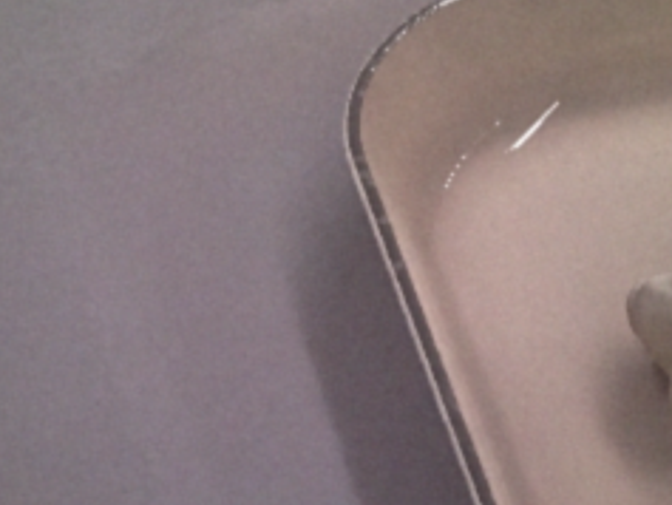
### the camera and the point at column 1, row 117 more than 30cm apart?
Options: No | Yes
Yes

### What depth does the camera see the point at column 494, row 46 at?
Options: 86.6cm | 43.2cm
43.2cm

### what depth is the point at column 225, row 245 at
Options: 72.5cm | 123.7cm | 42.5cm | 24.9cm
42.5cm

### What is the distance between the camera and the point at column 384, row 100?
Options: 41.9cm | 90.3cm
41.9cm

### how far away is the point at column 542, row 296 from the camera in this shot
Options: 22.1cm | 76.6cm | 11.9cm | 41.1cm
41.1cm

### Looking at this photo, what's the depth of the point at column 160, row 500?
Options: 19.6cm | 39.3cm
39.3cm

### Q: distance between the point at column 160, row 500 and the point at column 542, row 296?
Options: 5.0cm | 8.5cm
5.0cm

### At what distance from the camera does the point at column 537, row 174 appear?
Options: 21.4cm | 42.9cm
42.9cm

